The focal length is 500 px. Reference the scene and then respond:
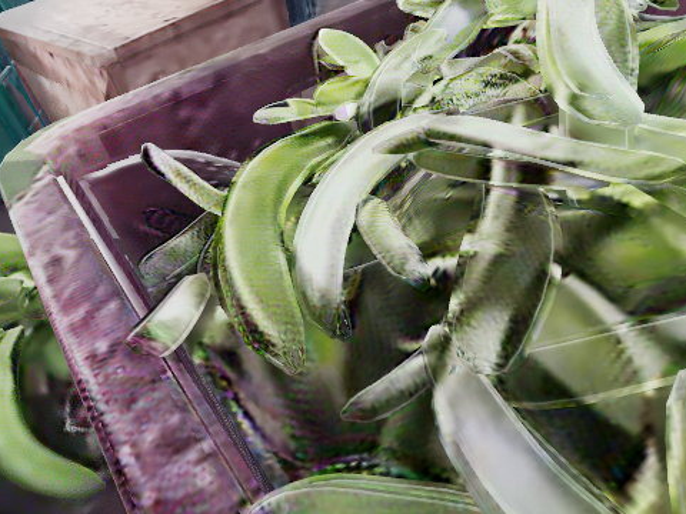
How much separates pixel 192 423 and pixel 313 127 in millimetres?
127

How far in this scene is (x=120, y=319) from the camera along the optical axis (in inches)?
4.89

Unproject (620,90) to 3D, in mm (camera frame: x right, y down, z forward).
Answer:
(64, -39, 120)

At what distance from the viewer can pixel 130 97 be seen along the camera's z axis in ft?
0.727

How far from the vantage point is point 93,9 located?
1.761ft

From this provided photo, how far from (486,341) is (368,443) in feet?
0.142

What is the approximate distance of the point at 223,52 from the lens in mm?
534

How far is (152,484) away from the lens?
9.2 centimetres

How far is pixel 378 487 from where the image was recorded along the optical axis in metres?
0.092

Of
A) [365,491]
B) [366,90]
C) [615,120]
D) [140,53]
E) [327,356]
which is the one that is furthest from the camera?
[140,53]

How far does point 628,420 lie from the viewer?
9.7cm

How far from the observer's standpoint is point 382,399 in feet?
0.359

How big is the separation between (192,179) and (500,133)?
97 millimetres

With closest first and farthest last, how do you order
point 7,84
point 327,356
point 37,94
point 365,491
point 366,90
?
point 365,491 → point 327,356 → point 366,90 → point 37,94 → point 7,84

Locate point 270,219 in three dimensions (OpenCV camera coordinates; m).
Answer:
(-0.021, -0.011, 0.146)

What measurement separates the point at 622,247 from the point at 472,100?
0.117 metres

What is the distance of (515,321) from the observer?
0.330ft

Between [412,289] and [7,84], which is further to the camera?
[7,84]

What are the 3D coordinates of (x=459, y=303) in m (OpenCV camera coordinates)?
(0.023, 0.009, 0.102)

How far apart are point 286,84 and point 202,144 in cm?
5.4

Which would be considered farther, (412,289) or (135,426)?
(412,289)

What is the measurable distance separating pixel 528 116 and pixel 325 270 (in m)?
0.070

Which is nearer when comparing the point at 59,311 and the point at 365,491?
the point at 365,491
